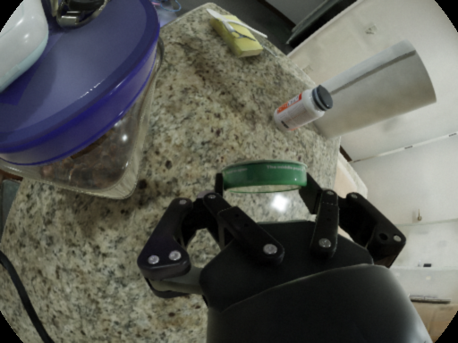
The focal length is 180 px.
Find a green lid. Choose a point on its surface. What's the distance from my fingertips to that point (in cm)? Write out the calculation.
Where the fingertips would meet: pixel (261, 179), depth ~ 17.0 cm
Green lid: pixel (272, 174), depth ~ 11.9 cm
Forward = object depth - fingertip depth = 11.9 - 17.0 = -5.1 cm
Right of the fingertips ~ -0.2 cm
Down from the fingertips ~ -0.5 cm
Total distance = sqrt(forward**2 + right**2 + down**2) = sqrt((-5.1)**2 + (-0.2)**2 + (-0.5)**2) = 5.1 cm
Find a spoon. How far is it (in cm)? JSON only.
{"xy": [213, 13], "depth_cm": 28.1}
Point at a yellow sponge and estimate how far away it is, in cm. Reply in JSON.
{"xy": [245, 48], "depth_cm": 30.2}
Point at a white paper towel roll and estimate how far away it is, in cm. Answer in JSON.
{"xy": [368, 90], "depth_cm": 24.8}
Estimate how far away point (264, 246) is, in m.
0.070
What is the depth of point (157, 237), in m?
0.082
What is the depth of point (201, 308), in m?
0.205
